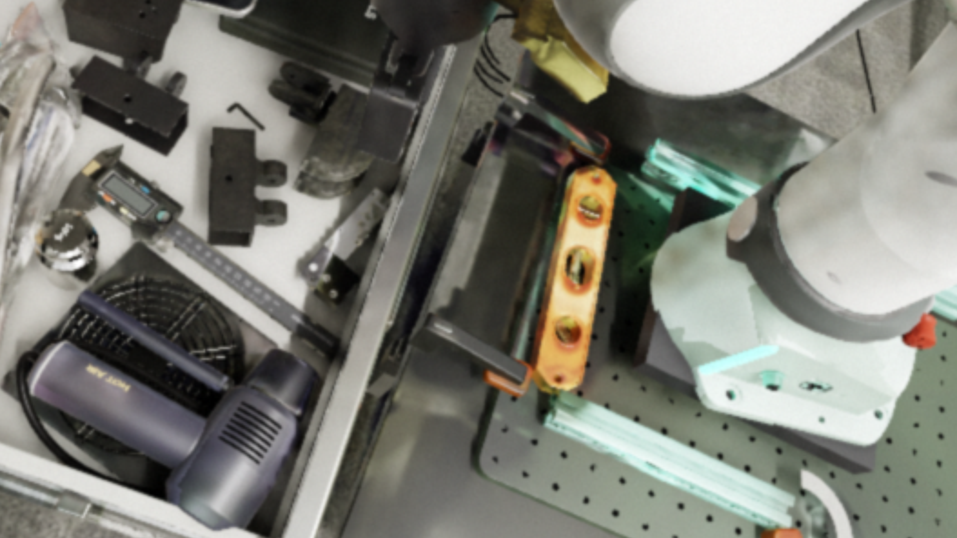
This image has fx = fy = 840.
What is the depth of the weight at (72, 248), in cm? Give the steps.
True size ≈ 3.9 cm
Opposite edges: (38, 259), (97, 240)
Apparent size = √((97 - 38)² + (259 - 240)²) = 62 px
Distance from the camera = focal length · true size / apparent size = 840 · 3.9 / 62 = 52.8 cm
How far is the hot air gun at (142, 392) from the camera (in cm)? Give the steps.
True size ≈ 16.0 cm
Opposite edges: (41, 348), (288, 457)
Apparent size = √((288 - 41)² + (457 - 348)²) = 270 px
Distance from the camera = focal length · true size / apparent size = 840 · 16.0 / 270 = 49.8 cm
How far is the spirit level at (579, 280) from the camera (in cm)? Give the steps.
True size ≈ 4.3 cm
Opposite edges: (548, 275), (598, 284)
Apparent size = √((598 - 548)² + (284 - 275)²) = 51 px
Distance from the camera = focal length · true size / apparent size = 840 · 4.3 / 51 = 70.8 cm
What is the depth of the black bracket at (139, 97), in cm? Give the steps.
True size ≈ 8.1 cm
Opposite edges: (83, 68), (188, 122)
Apparent size = √((188 - 83)² + (122 - 68)²) = 118 px
Distance from the camera = focal length · true size / apparent size = 840 · 8.1 / 118 = 57.7 cm
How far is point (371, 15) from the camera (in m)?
0.686
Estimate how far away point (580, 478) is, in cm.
64.2
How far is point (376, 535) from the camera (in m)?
0.599
